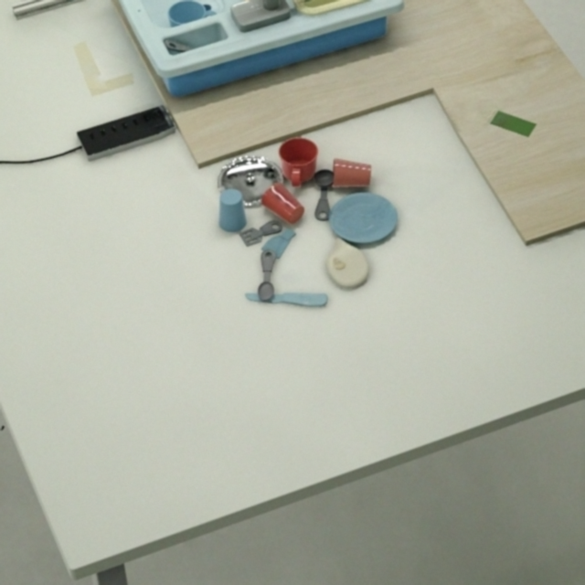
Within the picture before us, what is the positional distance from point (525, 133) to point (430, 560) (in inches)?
31.64

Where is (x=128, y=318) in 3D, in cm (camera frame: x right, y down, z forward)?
(-23.1, 3.7, 324.7)

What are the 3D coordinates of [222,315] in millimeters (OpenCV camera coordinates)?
(-98, 33, 3243)

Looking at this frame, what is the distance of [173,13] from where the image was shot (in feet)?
11.688

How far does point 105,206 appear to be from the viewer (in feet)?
11.128

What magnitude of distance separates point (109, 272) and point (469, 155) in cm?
56.8

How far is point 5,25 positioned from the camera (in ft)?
12.011

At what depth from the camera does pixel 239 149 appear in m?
3.441

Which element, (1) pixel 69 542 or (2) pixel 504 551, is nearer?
(1) pixel 69 542

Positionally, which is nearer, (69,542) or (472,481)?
(69,542)

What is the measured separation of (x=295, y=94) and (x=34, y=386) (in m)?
0.657

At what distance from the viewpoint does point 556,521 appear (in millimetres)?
3884

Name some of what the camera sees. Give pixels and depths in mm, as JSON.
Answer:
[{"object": "red tumbler", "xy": [275, 192], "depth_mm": 3342}, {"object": "blue utensil", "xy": [281, 243], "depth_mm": 3326}, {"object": "usb hub", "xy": [112, 143], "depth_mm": 3457}, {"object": "blue plate", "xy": [348, 212], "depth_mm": 3359}, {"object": "grey faucet", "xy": [248, 15], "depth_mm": 3483}, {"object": "red cup", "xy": [300, 167], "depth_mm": 3376}]

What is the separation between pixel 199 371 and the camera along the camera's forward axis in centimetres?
317.8

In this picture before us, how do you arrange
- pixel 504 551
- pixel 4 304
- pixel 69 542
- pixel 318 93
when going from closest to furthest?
pixel 69 542 → pixel 4 304 → pixel 318 93 → pixel 504 551

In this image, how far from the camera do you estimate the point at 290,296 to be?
10.680 feet

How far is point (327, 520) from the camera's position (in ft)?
12.810

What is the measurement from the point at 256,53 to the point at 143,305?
48.1cm
